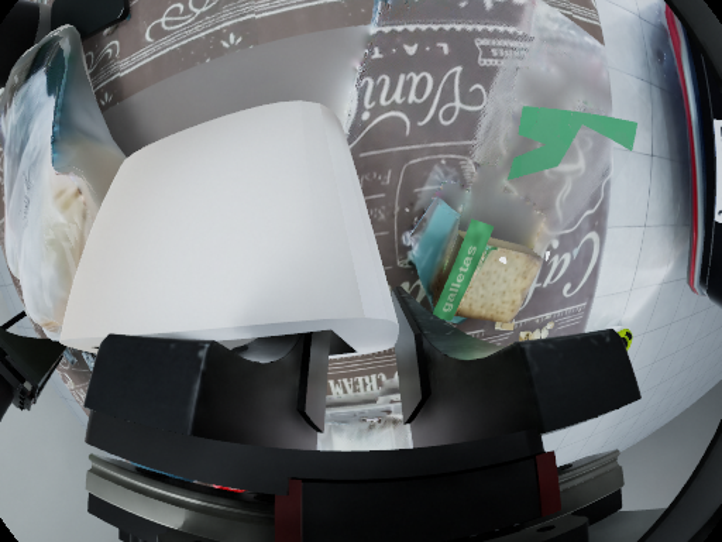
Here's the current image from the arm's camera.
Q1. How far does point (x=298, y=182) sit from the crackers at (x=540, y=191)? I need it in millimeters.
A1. approximately 157 millimeters

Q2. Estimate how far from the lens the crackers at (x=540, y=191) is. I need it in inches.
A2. approximately 6.5 inches

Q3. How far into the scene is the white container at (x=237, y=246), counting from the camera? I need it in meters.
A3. approximately 0.077 meters

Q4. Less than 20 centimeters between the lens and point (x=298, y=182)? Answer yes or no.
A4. yes

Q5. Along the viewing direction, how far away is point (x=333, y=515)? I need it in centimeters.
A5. approximately 2.3 centimeters

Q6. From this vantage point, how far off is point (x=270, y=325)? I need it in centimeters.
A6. approximately 6.9 centimeters

